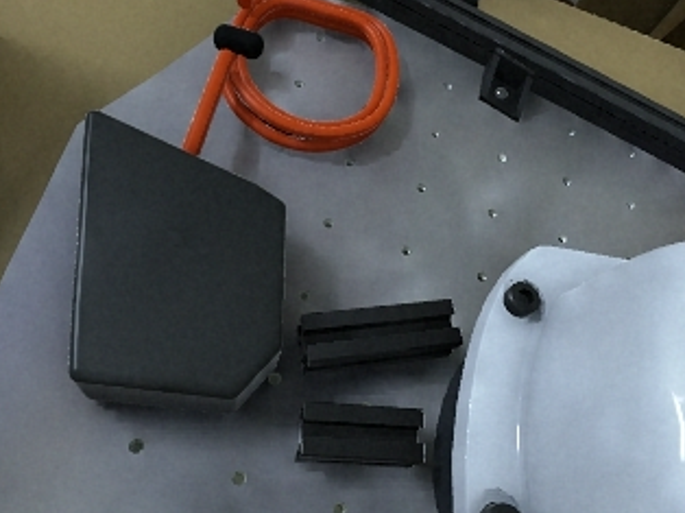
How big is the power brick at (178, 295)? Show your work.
Physical size ≈ 10.3 cm
Opposite edges: (171, 407), (189, 153)
Apparent size = √((189 - 171)² + (407 - 153)²) = 255 px
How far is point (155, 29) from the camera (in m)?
0.312
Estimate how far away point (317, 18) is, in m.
0.318
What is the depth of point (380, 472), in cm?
21.7
